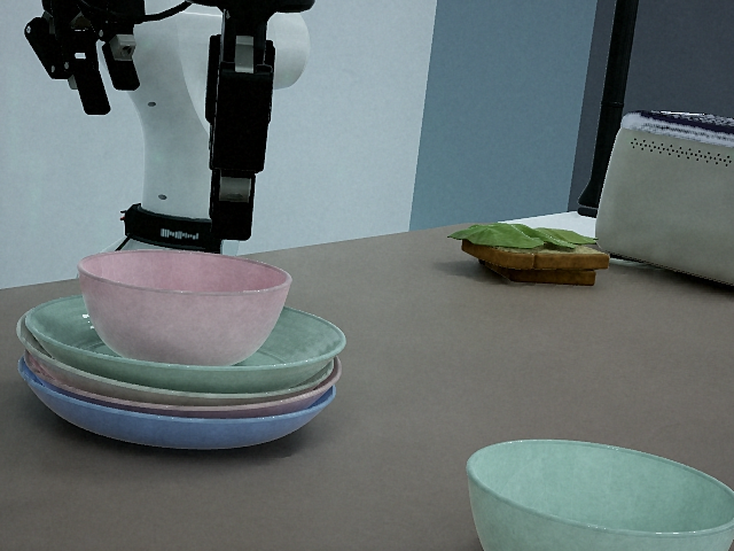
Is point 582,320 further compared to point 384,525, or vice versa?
point 582,320

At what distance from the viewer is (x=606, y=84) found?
2149mm

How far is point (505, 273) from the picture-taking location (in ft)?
5.141

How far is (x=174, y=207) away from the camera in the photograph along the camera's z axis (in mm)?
1638

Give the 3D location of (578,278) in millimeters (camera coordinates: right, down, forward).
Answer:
(226, 3, 1571)

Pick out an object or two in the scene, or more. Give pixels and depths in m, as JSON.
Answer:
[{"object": "green lettuce leaf", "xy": [486, 235], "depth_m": 1.557}, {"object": "blue plate", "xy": [165, 436], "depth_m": 0.849}, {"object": "pink bowl", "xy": [163, 299], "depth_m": 0.862}]

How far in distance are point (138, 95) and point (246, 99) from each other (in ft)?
2.930

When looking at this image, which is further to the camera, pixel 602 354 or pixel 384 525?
pixel 602 354

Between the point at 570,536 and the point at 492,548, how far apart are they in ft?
0.167

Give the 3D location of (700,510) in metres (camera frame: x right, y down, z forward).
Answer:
(0.168, 0.118, 0.743)

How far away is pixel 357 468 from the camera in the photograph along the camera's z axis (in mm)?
879

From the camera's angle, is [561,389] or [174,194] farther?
[174,194]

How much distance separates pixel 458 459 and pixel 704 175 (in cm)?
82.5

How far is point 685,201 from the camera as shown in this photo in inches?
65.48

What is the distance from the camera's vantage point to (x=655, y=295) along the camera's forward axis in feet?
5.157

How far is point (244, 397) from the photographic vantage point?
2.793 feet

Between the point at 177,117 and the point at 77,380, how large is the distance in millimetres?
793

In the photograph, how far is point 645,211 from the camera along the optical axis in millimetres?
1704
